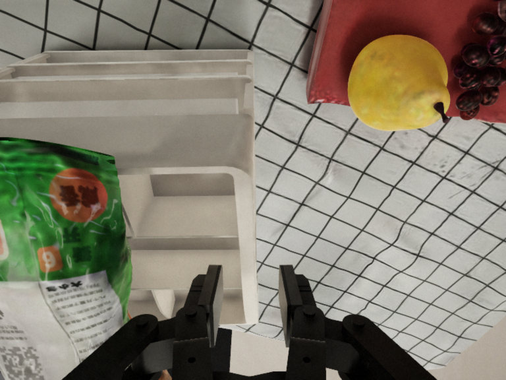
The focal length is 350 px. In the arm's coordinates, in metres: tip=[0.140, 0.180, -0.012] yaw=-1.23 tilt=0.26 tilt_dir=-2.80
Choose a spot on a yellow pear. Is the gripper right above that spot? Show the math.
Yellow pear: pixel (403, 74)
Where the gripper would land: (250, 265)
Gap right in the picture: about 0.111 m
Gap up in the picture: about 0.075 m
Picture right, in the arm's axes = (cos(yaw), sin(yaw)) = (cos(-1.23), sin(-1.23)) = (0.334, -0.942)
Picture up, in the arm's axes = (-sin(yaw), cos(yaw)) = (0.942, 0.334)
Move = gap right * picture right + gap up * picture up = 0.111 * (0.334, -0.942) + 0.075 * (0.942, 0.334) = (0.108, -0.080) m
Goal = tip + move = (0.140, 0.180) + (0.108, -0.080) = (0.248, 0.100) m
Distance to move = sqrt(0.108^2 + (-0.080)^2) = 0.134 m
Lined up (within 0.02 m)? 0.134 >= 0.02, so no
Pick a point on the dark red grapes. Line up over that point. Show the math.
Dark red grapes: pixel (483, 24)
Where the gripper would land: (250, 265)
Gap right in the picture: about 0.186 m
Gap up in the picture: about 0.103 m
Picture right, in the arm's axes = (cos(yaw), sin(yaw)) = (cos(-1.23), sin(-1.23)) = (0.334, -0.942)
Picture up, in the arm's axes = (-sin(yaw), cos(yaw)) = (0.942, 0.334)
Move = gap right * picture right + gap up * picture up = 0.186 * (0.334, -0.942) + 0.103 * (0.942, 0.334) = (0.159, -0.141) m
Goal = tip + move = (0.140, 0.180) + (0.159, -0.141) = (0.299, 0.039) m
Distance to move = sqrt(0.159^2 + (-0.141)^2) = 0.213 m
Lined up before the move (within 0.02 m)? 0.213 >= 0.02, so no
